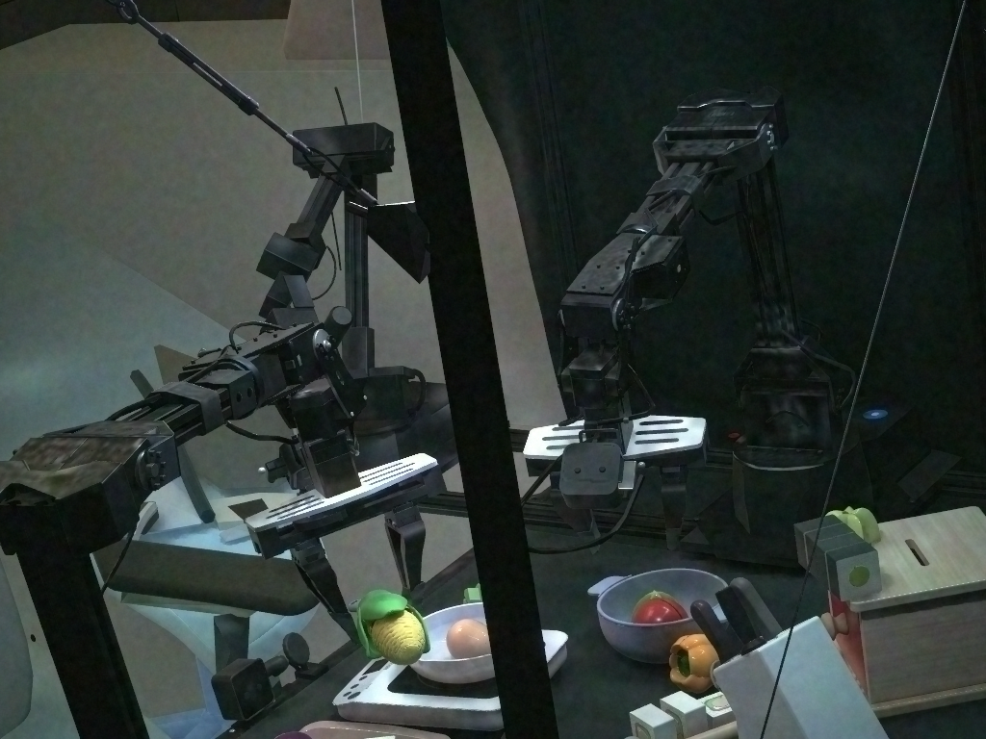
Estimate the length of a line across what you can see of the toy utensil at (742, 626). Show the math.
Real size ≈ 5.3 cm
Endpoints: (723, 588), (754, 649)
Size in the image = √((754 - 723)² + (649 - 588)²) = 68 px
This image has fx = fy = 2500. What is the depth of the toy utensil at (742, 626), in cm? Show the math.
Depth = focal length × real size / size in the image = 2500 × 5.3 / 68 = 194.9 cm
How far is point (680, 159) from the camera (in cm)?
218.6
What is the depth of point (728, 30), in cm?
248.4
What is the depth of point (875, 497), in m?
2.452
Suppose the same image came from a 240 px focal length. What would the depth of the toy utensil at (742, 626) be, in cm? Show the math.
Depth = focal length × real size / size in the image = 240 × 5.3 / 68 = 18.7 cm
